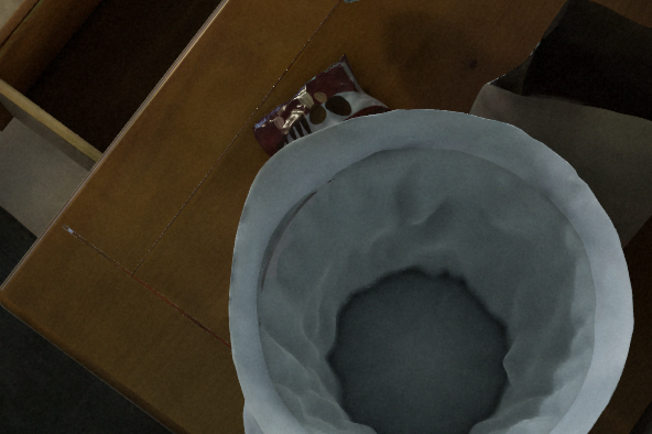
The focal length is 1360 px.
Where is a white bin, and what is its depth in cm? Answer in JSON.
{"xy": [400, 370], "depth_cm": 110.1}
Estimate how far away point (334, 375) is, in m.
1.09
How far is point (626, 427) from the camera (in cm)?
110.5
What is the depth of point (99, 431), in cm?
196.6
